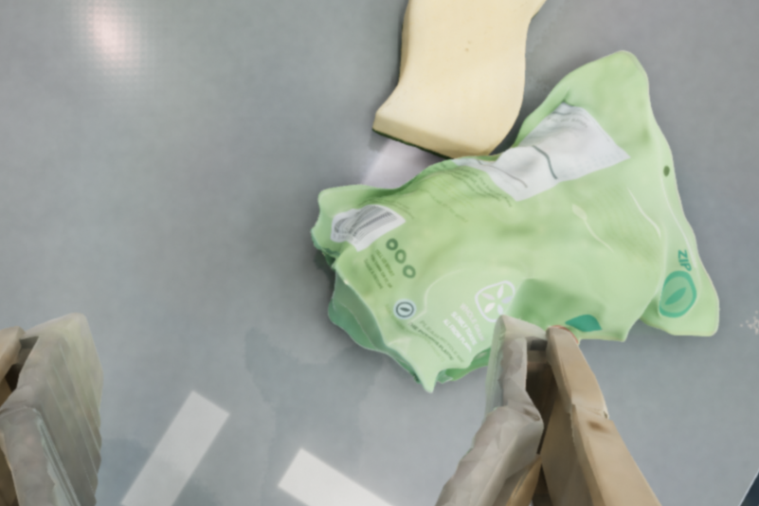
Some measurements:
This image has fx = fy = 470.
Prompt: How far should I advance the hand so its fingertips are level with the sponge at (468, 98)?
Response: 17.4 centimetres

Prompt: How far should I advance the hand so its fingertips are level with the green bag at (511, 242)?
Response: 9.4 centimetres

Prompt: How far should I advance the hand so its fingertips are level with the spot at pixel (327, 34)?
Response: 22.7 centimetres

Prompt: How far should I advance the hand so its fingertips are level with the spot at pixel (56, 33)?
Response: 22.7 centimetres

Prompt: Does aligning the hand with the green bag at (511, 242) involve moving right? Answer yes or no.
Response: yes

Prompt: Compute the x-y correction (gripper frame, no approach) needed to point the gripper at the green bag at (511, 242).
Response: right by 9.3 centimetres; down by 1.1 centimetres

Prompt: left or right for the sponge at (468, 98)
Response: right

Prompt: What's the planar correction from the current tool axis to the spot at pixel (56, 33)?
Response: left by 15.8 centimetres; up by 6.8 centimetres

